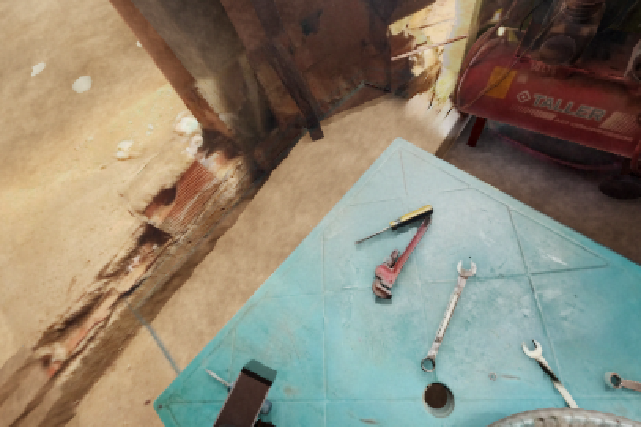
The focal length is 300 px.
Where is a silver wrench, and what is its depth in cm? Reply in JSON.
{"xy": [534, 353], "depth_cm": 47.8}
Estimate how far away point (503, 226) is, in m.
0.565
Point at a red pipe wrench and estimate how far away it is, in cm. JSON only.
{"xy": [385, 271], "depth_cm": 55.9}
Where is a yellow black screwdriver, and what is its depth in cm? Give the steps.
Position in the image: (414, 216)
Opposite edges: (354, 243), (432, 208)
Apparent size = sqrt((432 - 354)^2 + (243 - 208)^2) = 85 px
True size: about 16.9 cm
Depth = focal length * true size / apparent size = 300 * 16.9 / 85 = 59.6 cm
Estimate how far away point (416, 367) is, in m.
0.509
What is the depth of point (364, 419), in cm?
49.7
